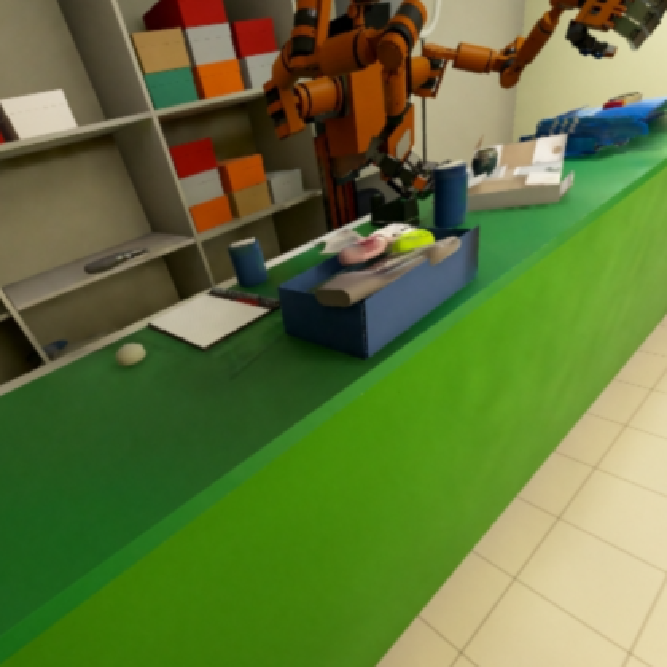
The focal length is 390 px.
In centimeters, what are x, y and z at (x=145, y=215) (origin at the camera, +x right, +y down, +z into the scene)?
(-97.9, -56.4, 205.4)

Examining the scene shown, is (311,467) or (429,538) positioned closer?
(311,467)

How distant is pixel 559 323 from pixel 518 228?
0.322 m

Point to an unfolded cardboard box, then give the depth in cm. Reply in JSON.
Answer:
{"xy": [529, 183], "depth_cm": 133.9}

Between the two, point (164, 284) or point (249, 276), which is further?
point (164, 284)

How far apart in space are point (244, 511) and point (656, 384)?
2072 millimetres

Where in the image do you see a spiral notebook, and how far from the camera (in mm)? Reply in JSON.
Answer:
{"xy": [198, 327], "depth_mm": 829}

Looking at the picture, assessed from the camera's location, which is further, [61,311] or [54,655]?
[61,311]

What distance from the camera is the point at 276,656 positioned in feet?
2.043

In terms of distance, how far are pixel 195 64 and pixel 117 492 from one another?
181.7 centimetres

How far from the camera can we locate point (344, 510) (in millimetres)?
661

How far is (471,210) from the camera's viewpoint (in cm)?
124.0

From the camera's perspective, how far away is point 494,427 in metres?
1.059

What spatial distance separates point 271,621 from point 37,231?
1920mm

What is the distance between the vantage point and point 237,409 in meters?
0.555

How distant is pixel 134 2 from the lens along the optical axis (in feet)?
6.233

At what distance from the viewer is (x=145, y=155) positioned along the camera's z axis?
174.4 cm

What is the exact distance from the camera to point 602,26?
143.2cm

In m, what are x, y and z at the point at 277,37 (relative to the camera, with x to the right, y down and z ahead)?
(-0.277, -1.274, 2.010)

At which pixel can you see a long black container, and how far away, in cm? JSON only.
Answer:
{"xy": [393, 212], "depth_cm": 120.6}

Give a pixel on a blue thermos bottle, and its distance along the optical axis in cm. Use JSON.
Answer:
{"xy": [448, 193], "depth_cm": 110.4}
